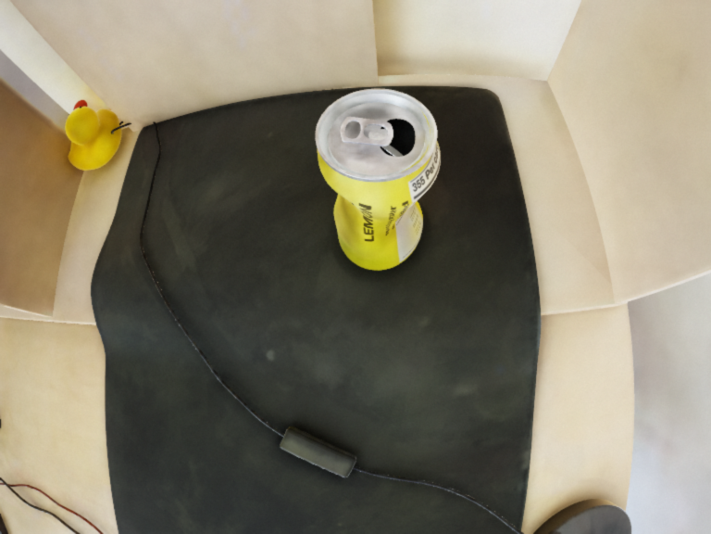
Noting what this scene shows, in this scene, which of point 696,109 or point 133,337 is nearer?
point 696,109

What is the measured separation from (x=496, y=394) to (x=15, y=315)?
581 millimetres

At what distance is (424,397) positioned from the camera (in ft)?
0.766

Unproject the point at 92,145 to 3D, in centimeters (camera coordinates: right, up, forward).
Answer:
(-30.7, 14.2, 28.7)

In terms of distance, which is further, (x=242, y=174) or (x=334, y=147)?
(x=242, y=174)

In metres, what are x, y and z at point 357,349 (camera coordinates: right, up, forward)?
(0.002, -0.060, 0.238)

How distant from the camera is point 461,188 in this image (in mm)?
259

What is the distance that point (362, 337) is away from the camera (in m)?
0.238

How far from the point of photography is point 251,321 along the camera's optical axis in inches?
9.67

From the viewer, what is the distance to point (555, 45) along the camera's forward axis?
0.277m

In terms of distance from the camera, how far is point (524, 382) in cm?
22.7

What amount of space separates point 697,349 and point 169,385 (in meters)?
0.774

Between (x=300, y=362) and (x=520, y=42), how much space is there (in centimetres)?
39.6

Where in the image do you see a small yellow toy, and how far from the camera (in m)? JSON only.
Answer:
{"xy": [96, 137], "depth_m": 0.287}

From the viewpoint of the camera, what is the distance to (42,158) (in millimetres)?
253

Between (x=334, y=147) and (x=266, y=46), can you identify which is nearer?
(x=334, y=147)

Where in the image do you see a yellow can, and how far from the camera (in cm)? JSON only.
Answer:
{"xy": [389, 177], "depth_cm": 12.9}

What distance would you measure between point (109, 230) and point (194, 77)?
18.0 cm

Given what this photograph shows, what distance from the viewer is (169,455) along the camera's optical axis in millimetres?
240
